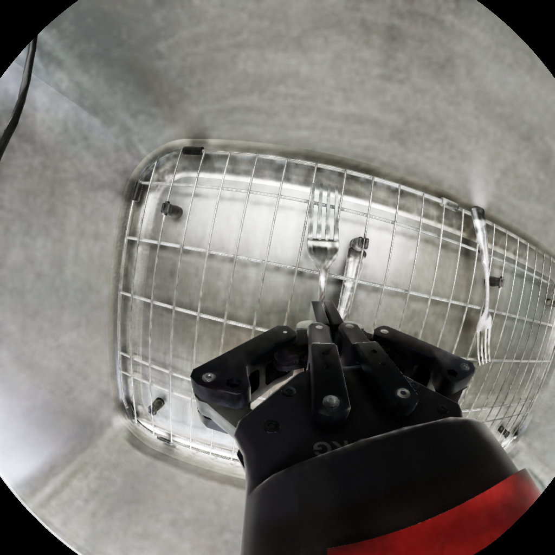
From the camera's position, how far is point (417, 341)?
0.103 metres

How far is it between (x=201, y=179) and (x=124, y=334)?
20.0cm

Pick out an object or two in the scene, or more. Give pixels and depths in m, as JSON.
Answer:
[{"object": "steel fork", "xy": [322, 251], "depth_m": 0.167}, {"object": "sink grid", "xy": [159, 403], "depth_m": 0.240}]

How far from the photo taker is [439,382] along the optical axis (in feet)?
0.251

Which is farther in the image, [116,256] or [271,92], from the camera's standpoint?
[116,256]

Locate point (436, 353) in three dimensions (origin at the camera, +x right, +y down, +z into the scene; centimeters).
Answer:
(7.6, 3.6, 9.2)

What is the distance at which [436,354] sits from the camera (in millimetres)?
90

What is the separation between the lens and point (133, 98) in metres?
0.121

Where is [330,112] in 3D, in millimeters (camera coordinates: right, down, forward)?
(36, -111, 129)

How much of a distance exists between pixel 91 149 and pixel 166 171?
92mm

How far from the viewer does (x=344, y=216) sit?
0.217m

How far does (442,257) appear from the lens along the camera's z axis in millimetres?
213

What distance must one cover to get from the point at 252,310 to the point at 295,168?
0.482 ft

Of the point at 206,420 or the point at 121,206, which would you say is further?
the point at 121,206

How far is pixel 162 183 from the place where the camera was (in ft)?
0.668

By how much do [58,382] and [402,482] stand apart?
0.884 ft

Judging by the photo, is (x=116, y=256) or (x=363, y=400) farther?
(x=116, y=256)

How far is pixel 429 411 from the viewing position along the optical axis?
62 millimetres
